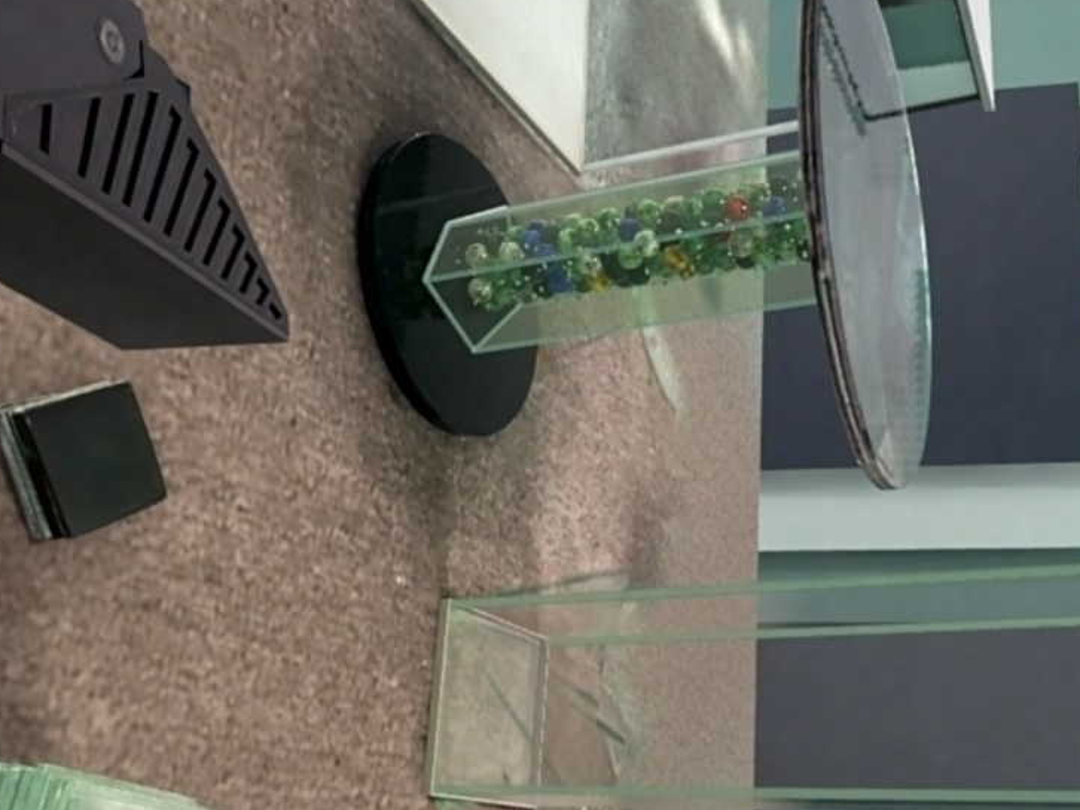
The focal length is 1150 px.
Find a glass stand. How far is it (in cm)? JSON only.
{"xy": [741, 231], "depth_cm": 59.6}
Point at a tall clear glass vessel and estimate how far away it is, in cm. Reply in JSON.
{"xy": [630, 679], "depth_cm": 62.0}
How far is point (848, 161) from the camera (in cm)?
53.8
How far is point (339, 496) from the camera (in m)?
0.598
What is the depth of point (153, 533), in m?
0.483
